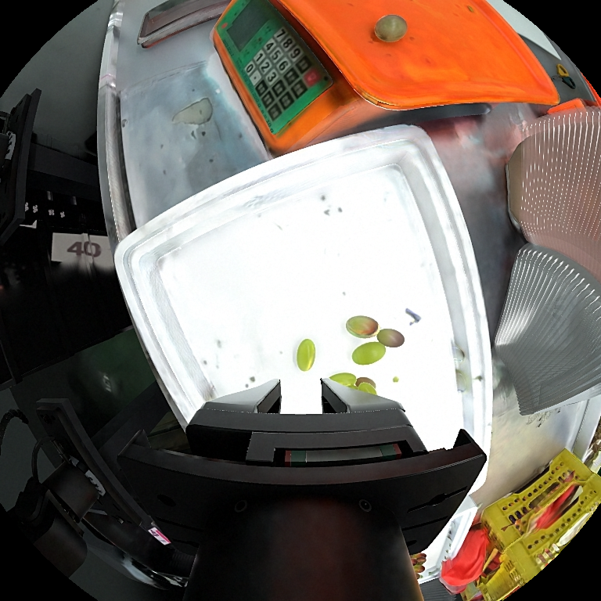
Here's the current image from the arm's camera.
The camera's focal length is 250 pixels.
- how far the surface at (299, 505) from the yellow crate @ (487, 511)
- 64.2 cm
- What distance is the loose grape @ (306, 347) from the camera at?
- 21.4 cm
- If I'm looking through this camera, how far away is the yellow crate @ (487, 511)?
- 29.4 cm
